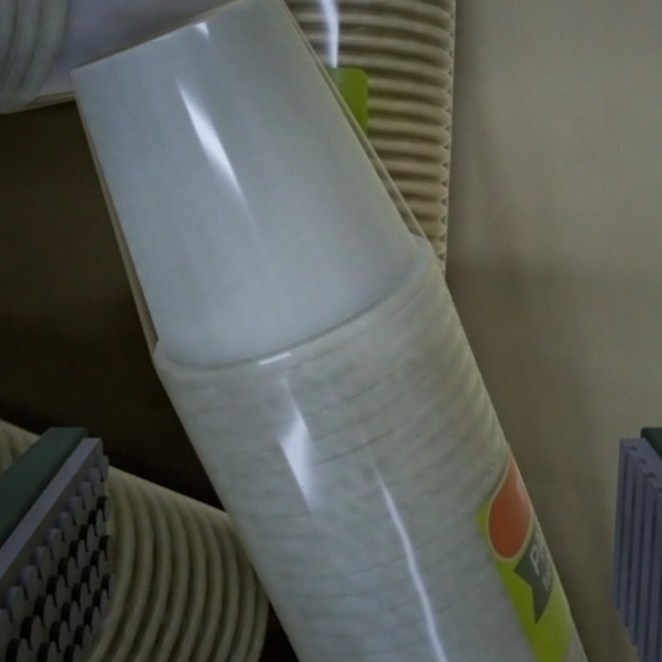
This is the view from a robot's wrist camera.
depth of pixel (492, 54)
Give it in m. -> 0.246 m from the camera.
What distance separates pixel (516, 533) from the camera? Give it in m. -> Approximately 0.181 m.
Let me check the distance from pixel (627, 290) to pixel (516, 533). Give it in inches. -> approx 3.1 in
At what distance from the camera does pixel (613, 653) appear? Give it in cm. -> The depth is 26.1 cm.
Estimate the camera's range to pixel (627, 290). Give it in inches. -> That's 9.2 in.
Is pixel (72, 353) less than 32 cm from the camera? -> Yep
